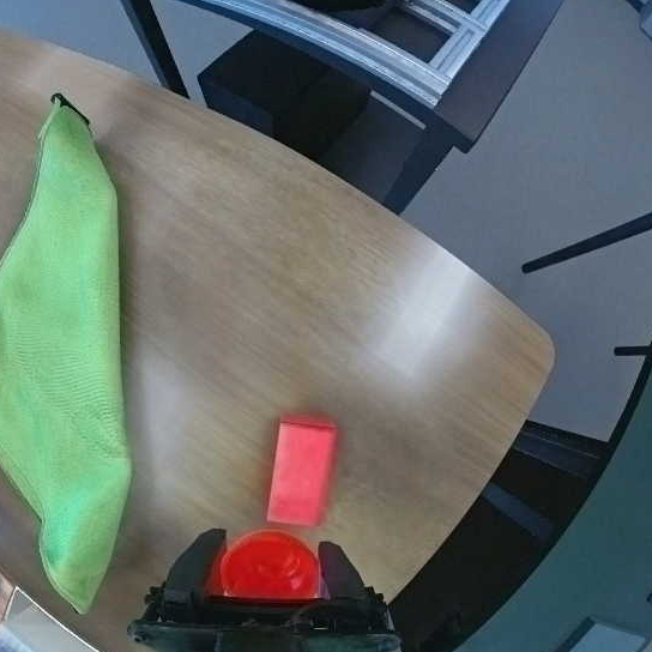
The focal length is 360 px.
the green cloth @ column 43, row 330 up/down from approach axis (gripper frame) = 11.6 centimetres up.
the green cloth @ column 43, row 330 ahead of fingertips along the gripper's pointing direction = 3.7 centimetres.
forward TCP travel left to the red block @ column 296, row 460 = 2.1 centimetres.
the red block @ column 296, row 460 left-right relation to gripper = Right.
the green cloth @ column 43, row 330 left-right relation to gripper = Left.
